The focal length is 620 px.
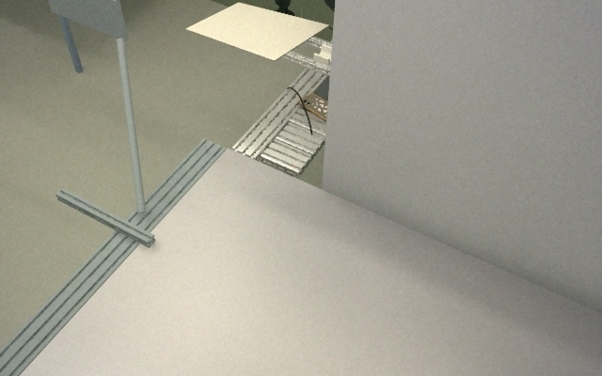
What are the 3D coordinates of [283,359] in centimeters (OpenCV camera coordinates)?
(-4.3, 42.2, 151.6)

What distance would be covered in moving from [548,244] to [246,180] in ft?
2.87

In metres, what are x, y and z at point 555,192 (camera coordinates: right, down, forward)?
(0.590, 0.010, 1.430)

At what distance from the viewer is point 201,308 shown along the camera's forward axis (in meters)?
1.60

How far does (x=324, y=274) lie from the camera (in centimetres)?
167.8

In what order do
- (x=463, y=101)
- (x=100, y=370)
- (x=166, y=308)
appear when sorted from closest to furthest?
(x=463, y=101), (x=100, y=370), (x=166, y=308)

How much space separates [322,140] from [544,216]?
76.7cm

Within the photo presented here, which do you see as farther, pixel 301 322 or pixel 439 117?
pixel 301 322

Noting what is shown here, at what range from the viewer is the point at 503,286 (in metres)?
1.67

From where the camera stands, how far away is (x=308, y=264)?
66.87 inches

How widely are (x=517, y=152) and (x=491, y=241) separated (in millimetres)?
329

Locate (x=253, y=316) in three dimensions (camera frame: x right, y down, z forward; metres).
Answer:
(-0.123, 0.331, 1.592)

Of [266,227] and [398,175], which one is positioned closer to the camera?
[398,175]

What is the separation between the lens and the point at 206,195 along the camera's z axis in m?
1.85

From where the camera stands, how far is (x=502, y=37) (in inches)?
48.62

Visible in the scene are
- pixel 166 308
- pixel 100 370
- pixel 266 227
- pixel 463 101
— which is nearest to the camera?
pixel 463 101

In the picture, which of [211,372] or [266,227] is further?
[266,227]

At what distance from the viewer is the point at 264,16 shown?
1786 mm

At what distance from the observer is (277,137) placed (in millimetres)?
2018

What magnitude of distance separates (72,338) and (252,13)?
101.7cm

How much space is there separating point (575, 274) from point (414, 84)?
0.66m

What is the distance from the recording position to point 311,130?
6.672 feet

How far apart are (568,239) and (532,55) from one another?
0.52 metres
